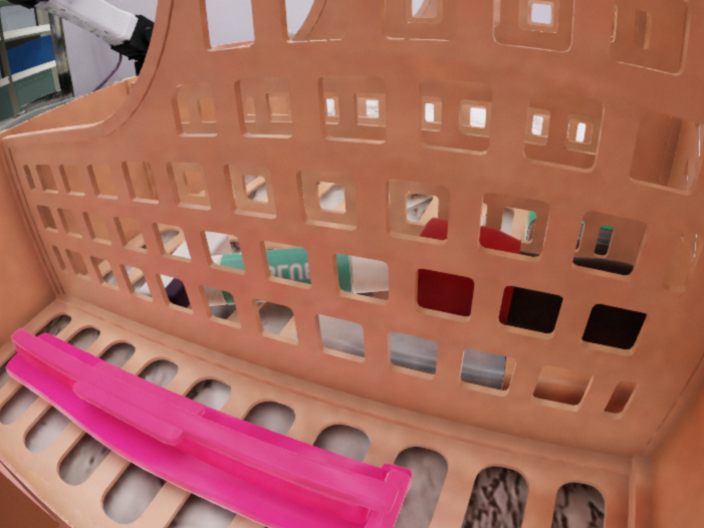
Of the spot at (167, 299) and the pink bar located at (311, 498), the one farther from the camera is the spot at (167, 299).
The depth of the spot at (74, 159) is 12.6 centimetres.
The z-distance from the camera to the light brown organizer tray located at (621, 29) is 10.9 centimetres.
